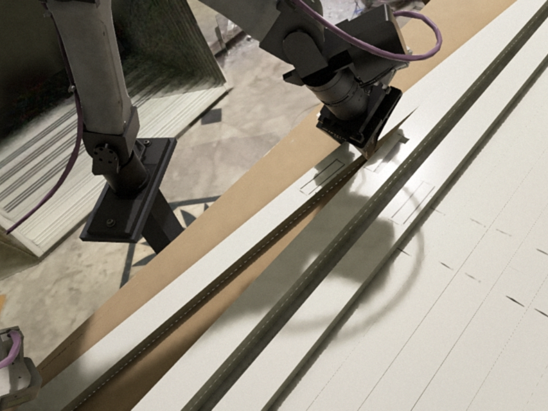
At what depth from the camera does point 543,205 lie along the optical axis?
1.844 ft

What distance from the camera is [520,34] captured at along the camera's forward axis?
75.2 cm

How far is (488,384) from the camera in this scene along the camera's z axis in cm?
44.5

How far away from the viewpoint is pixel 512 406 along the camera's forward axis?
42.9 centimetres

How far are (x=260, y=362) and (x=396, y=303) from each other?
0.580 ft

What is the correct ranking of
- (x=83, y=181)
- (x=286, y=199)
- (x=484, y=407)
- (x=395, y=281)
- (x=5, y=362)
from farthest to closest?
(x=83, y=181) → (x=286, y=199) → (x=395, y=281) → (x=484, y=407) → (x=5, y=362)

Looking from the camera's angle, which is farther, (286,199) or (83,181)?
(83,181)

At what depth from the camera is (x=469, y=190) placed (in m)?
0.60

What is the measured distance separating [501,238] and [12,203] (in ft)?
6.70

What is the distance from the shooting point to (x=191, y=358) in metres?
0.48

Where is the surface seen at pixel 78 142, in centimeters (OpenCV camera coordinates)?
(-26.0, -8.4, 57.8)

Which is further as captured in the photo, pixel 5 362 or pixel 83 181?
pixel 83 181

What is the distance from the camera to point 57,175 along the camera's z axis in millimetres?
2031

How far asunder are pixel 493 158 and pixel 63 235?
1717mm

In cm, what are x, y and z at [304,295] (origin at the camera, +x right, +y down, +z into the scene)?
(3.9, 11.4, 54.5)

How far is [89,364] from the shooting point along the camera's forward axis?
53.9 cm

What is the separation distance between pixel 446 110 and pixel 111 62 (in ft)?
1.57
